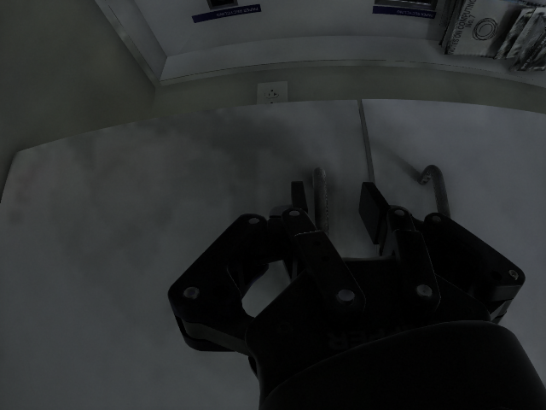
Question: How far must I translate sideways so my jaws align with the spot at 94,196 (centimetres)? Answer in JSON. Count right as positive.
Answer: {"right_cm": -20.3}

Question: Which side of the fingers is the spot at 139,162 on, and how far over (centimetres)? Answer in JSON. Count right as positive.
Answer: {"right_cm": -15.6}

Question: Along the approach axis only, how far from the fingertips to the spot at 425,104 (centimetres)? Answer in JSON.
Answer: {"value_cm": 7.1}

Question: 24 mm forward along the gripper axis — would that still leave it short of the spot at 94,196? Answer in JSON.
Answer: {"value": true}

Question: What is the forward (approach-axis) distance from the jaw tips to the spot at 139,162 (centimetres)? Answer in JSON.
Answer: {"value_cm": 6.0}

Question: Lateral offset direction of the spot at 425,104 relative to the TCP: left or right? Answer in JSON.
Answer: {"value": "right"}

